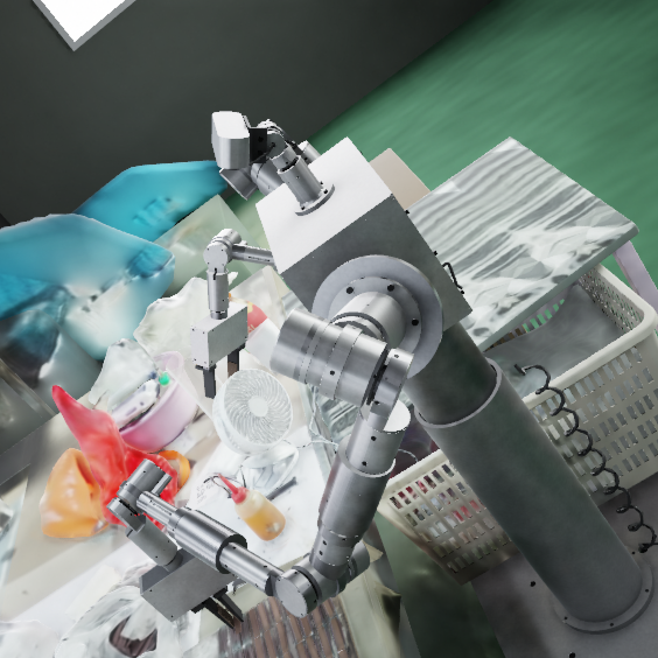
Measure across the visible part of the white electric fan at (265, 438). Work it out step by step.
True size ≈ 23.4 cm
Opposite edges: (232, 375), (286, 478)
Apparent size = √((286 - 232)² + (478 - 375)²) = 116 px
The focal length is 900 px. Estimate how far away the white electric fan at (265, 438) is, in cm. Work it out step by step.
Depth = focal length × true size / apparent size = 900 × 23.4 / 116 = 181.6 cm
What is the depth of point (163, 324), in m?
2.47
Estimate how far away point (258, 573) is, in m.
1.18
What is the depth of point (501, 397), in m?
1.41
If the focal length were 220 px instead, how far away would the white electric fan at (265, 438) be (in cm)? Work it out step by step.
Depth = focal length × true size / apparent size = 220 × 23.4 / 116 = 44.4 cm
